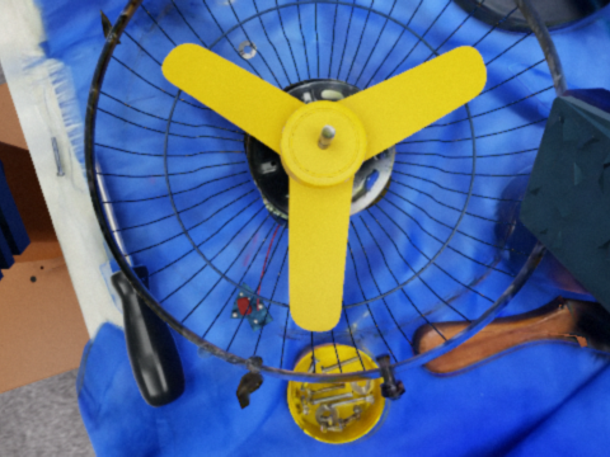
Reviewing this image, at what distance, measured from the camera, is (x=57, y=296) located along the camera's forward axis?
0.804 m

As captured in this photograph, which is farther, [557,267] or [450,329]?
[450,329]

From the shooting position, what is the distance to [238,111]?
27.5 centimetres

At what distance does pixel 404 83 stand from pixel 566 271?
0.153 metres

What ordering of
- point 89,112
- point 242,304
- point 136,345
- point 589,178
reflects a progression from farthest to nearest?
point 242,304, point 136,345, point 89,112, point 589,178

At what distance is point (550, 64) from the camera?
0.261 meters

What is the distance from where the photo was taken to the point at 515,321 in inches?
13.84

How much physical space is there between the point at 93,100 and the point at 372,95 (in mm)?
167

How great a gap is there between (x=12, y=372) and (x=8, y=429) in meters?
0.396

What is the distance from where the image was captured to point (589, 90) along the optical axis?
70 millimetres

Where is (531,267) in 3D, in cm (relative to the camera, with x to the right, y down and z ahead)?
(12.6, 2.2, 25.6)

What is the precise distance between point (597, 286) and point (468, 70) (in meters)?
0.259

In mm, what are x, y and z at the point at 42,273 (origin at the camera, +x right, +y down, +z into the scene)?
(-500, 86, 803)

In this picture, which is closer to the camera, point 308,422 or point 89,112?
point 89,112

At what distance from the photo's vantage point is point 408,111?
0.936ft

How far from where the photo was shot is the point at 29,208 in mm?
548

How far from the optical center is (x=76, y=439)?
1.065 m
